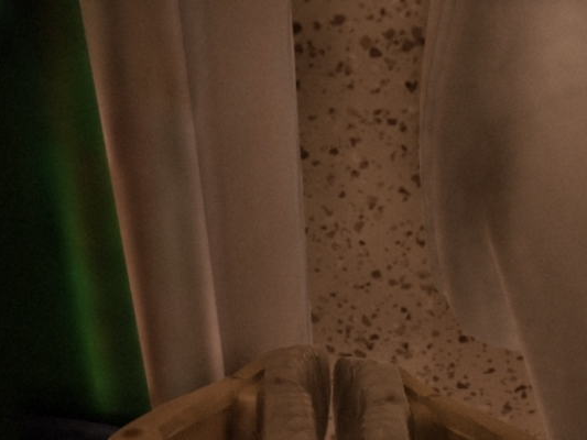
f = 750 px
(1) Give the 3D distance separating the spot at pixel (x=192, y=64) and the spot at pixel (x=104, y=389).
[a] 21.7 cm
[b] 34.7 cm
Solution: [a]
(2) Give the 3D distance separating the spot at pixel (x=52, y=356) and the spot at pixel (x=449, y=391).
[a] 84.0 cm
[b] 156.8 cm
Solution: [a]
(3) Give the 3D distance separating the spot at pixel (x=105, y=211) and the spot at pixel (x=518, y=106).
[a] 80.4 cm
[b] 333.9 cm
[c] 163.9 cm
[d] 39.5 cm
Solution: [d]
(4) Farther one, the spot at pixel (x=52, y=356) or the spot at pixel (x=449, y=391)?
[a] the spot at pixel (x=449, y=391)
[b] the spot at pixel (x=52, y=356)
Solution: [a]
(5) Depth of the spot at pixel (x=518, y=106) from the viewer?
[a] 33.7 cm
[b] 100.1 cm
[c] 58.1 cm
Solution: [c]
